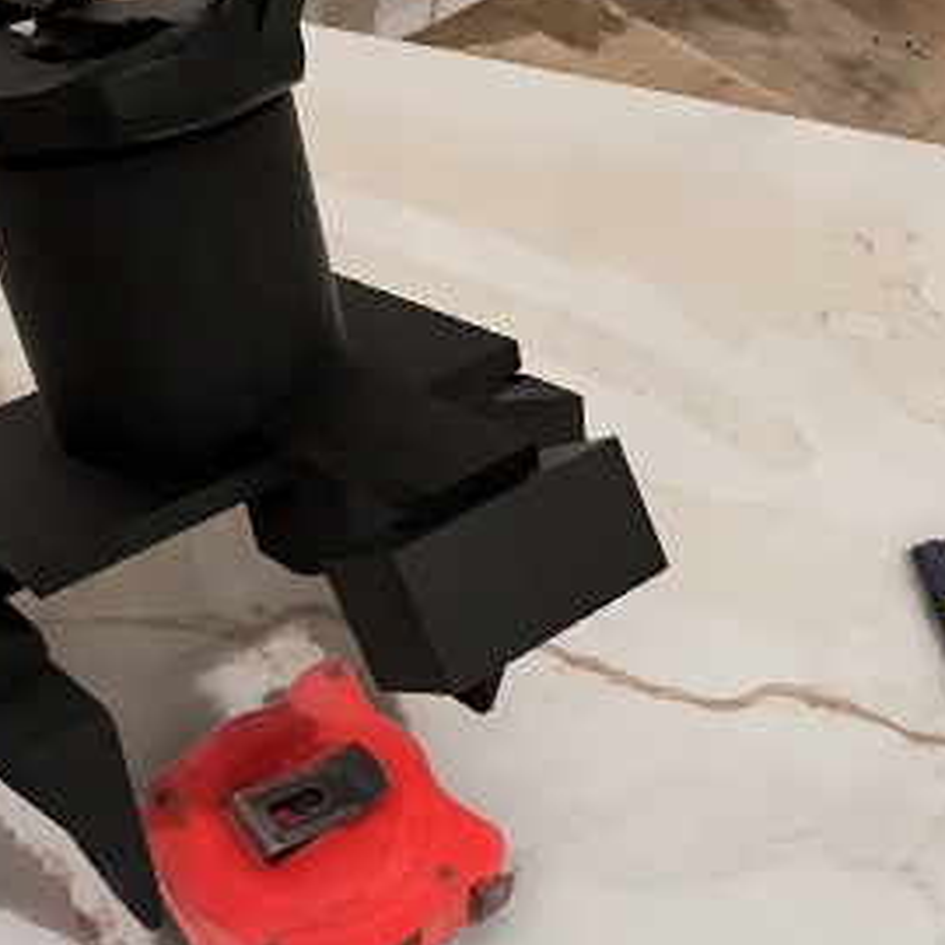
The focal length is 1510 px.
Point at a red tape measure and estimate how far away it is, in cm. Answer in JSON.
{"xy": [285, 796], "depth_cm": 33.9}
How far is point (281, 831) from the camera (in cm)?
33.3
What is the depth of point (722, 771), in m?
0.409
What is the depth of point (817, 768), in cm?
41.4
